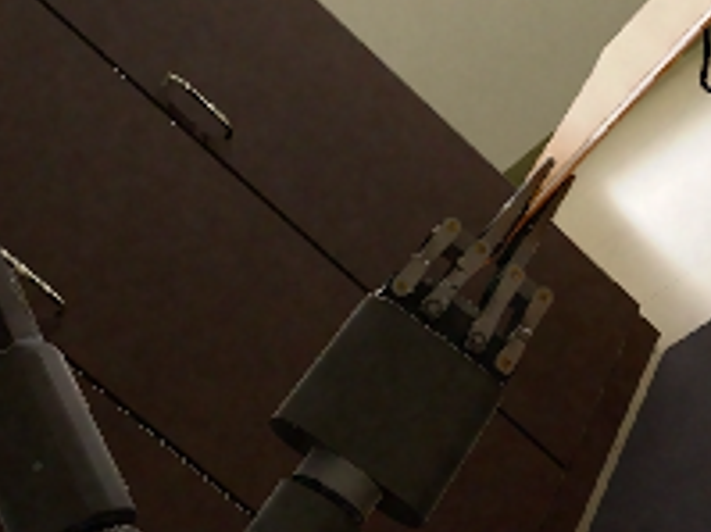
the orange folder near x=677, y=41 camera depth (m) ... 0.73
3D distance between the orange folder near x=677, y=41 and the surface at x=69, y=226 (m) ... 1.89
the surface at x=80, y=208 depth (from camera) (m) ... 2.55
the surface at x=248, y=315 vs the surface at x=41, y=408 closest ... surface at x=41, y=408
viewer distance to the surface at x=101, y=119 (m) ... 2.66
spatial distance the surface at x=248, y=315 to the surface at x=41, y=408 (m) ... 1.82
